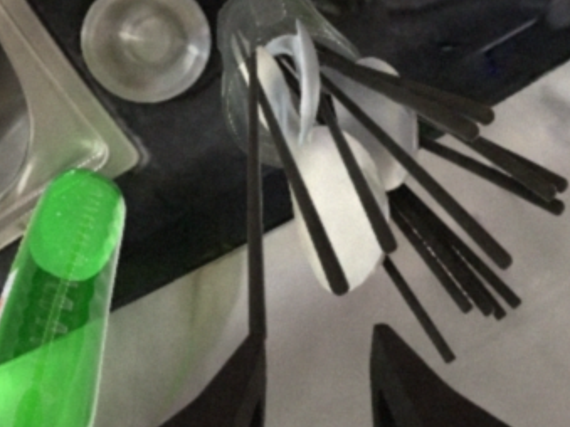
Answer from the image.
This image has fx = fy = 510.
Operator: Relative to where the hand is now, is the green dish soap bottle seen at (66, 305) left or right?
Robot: Relative to my fingers, the green dish soap bottle seen at (66, 305) is on my left.
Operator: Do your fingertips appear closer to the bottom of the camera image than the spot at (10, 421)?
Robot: No.
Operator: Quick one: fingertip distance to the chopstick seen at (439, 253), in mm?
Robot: The gap between the jaw tips and the chopstick seen at (439, 253) is about 88 mm.
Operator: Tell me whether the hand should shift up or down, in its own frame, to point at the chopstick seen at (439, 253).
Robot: To aim directly at the chopstick seen at (439, 253), the end effector must shift, in its own frame, down.
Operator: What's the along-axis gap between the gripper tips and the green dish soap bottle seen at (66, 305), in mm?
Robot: The green dish soap bottle seen at (66, 305) lies ahead of the gripper tips, along the gripper axis, by 115 mm.
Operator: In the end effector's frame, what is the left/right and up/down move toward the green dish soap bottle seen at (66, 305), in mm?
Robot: Aligning the claw with the green dish soap bottle seen at (66, 305) in the gripper's own frame takes 134 mm to the left and 90 mm down.
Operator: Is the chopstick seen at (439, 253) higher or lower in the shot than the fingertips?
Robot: In the shot, the chopstick seen at (439, 253) appears higher than the fingertips.
